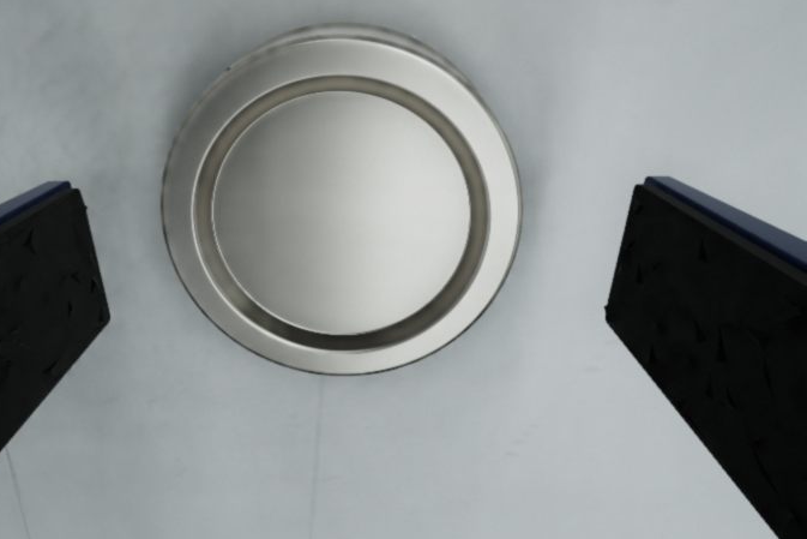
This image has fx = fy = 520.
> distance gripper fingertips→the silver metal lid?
1.8 centimeters
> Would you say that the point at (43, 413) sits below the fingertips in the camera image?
yes
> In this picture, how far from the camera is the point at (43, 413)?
14.9 centimeters
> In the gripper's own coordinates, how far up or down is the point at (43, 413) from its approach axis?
6.6 centimeters down
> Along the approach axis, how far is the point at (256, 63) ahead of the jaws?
1.3 centimeters
